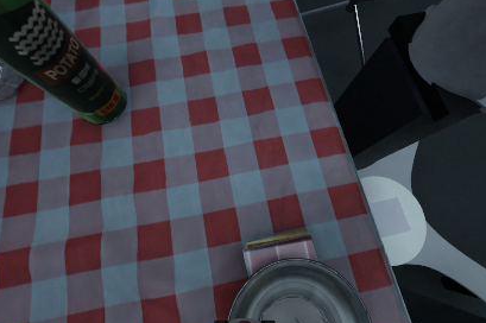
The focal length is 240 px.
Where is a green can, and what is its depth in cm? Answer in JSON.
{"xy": [11, 11], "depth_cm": 18.0}
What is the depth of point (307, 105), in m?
0.350
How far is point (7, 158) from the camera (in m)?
0.322
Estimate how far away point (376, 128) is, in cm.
46.3
